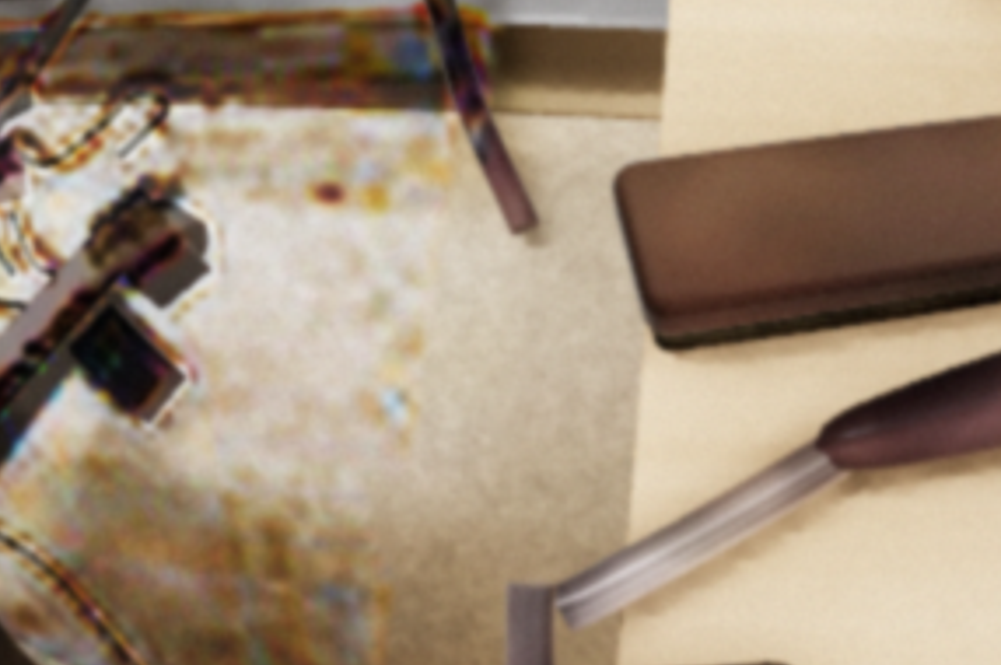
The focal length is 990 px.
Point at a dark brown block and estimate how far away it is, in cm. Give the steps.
Location: (761, 208)
Opposite edges: (866, 129), (893, 318)
Span in the image = sqrt((893 - 866)^2 + (318 - 129)^2) = 191 px
Real span: about 4.4 cm
Distance from the camera = focal length * real span / span in the image = 990 * 4.4 / 191 = 22.8 cm
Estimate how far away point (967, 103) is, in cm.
25.6
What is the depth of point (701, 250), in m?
0.212
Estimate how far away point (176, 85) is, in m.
0.825
